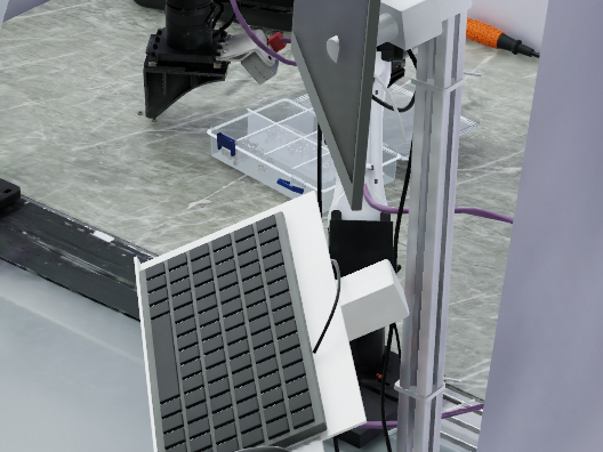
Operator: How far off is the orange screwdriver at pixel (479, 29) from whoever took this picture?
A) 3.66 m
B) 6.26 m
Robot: A)
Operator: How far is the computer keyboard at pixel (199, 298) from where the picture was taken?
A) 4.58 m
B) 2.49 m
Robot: B)
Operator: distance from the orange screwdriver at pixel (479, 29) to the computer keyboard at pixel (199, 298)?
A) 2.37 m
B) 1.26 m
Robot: B)
